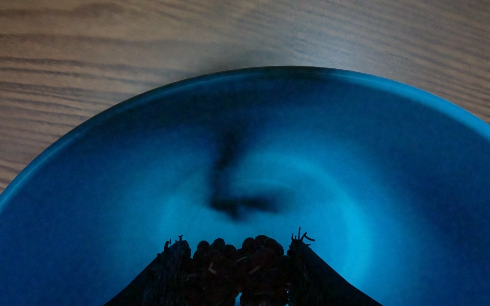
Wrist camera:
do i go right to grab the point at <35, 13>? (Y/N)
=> N
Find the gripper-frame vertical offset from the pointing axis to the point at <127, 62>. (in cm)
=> up 7.9
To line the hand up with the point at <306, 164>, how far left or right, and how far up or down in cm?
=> right 3.5, up 2.9
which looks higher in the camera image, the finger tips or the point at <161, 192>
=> the point at <161, 192>
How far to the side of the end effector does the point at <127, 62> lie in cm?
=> left 7.2
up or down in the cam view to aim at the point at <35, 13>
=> up
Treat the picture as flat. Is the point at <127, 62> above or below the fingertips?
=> above
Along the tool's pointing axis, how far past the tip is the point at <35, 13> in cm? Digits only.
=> 8.5
